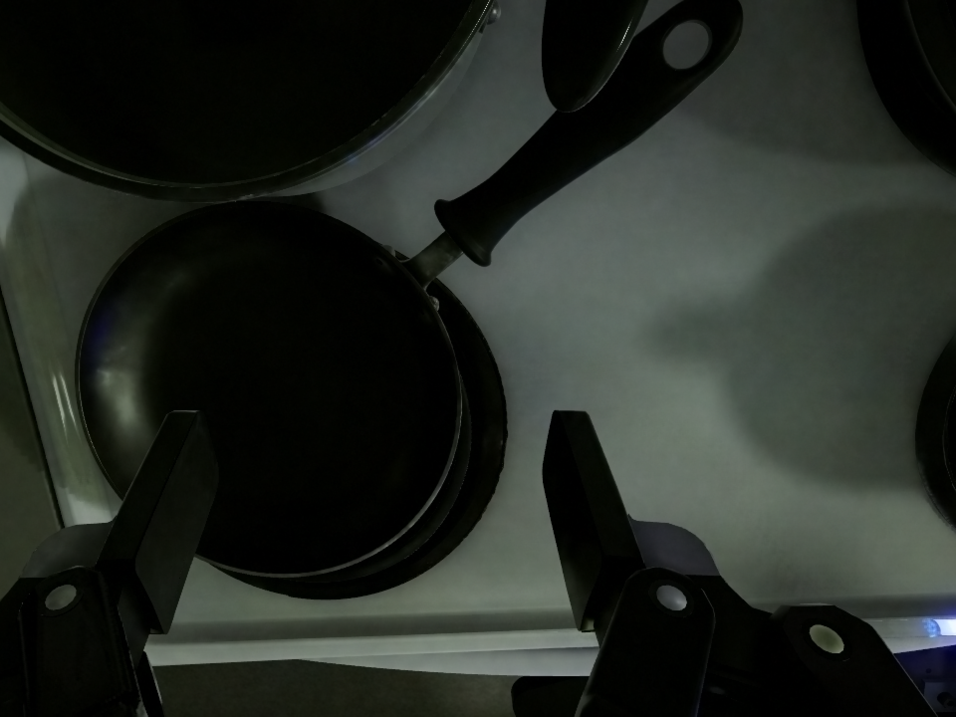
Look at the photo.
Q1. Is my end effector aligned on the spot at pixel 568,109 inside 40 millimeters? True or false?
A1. false

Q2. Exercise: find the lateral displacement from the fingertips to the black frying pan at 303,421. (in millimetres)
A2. 54 millimeters left

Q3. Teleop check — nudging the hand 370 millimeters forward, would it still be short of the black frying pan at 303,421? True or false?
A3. false

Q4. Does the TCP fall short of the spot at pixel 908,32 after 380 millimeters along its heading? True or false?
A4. false

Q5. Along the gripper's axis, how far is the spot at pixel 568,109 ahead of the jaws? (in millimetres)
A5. approximately 116 millimeters

